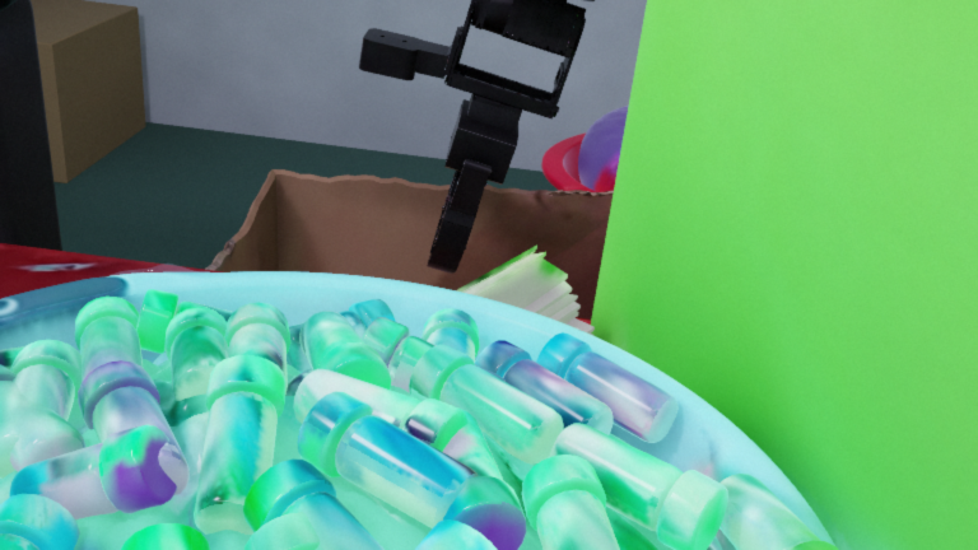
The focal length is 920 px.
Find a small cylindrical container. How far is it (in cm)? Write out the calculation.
Position in the image: (557, 516)
Opposite edges: (528, 518), (605, 497)
Size in the image = √((605 − 528)² + (518 − 497)²) = 80 px
Real size ≈ 2.1 cm
Distance = focal length × real size / size in the image = 920 × 2.1 / 80 = 24.1 cm
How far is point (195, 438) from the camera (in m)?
0.26
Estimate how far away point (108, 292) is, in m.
0.34
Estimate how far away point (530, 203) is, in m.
1.01
